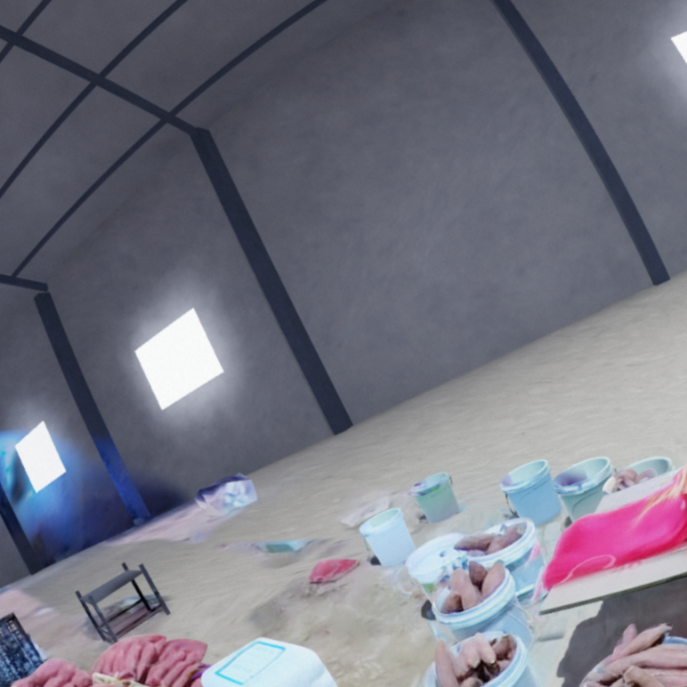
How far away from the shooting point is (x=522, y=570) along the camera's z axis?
4.473 feet

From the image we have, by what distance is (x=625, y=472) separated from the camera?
1318 mm

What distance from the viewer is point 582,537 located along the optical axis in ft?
3.23

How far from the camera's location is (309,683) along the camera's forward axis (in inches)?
47.29

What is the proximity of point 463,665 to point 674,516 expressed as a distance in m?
0.46

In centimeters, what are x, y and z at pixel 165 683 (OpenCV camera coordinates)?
(-61.1, 109.2, 156.3)

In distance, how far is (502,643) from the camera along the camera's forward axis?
0.91 metres

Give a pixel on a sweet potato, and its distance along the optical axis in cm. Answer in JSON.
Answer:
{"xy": [657, 658], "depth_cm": 59.6}

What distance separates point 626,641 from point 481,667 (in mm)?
279

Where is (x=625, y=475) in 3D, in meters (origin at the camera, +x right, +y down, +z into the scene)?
(0.702, 0.320, 1.265)

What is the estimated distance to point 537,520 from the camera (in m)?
1.88

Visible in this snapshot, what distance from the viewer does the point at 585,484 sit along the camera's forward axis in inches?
61.01

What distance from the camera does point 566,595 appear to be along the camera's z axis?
0.84 metres

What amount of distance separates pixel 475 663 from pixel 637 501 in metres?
0.43
